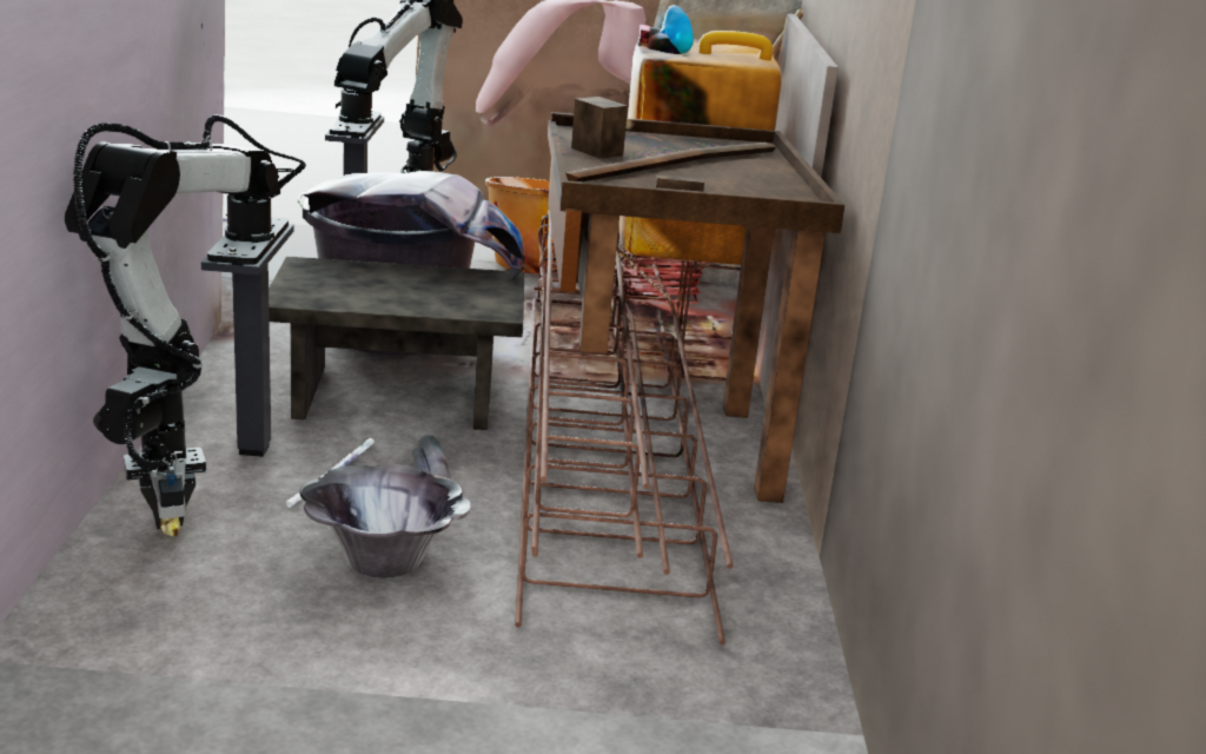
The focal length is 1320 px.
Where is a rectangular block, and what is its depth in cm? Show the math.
Position in the image: (601, 141)
Edges: (596, 157), (601, 97)
Size in pixels = sqrt((601 - 596)^2 + (157 - 97)^2) = 60 px
Real size: about 9.9 cm
Depth = focal length * real size / size in pixels = 1320 * 9.9 / 60 = 217.8 cm
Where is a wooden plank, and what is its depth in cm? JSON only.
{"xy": [641, 165], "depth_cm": 201.1}
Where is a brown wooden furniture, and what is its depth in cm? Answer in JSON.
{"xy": [585, 215], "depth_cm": 220.1}
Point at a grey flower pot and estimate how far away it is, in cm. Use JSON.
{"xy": [372, 522], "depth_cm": 184.5}
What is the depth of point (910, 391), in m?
1.47
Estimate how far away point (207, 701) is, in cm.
150.0
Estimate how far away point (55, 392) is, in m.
1.68
